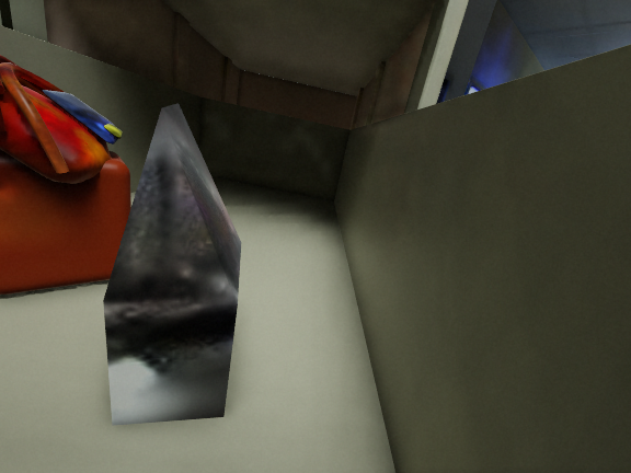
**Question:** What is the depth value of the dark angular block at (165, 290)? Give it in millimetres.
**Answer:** 99

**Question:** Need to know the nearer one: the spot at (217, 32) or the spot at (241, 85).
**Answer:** spot at (217, 32)

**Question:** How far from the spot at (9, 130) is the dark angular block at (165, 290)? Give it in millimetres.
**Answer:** 126

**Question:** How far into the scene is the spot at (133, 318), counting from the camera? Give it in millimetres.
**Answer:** 98

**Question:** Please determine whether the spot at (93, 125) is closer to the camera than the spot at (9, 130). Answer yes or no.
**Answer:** no

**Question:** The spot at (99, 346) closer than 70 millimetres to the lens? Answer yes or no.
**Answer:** no

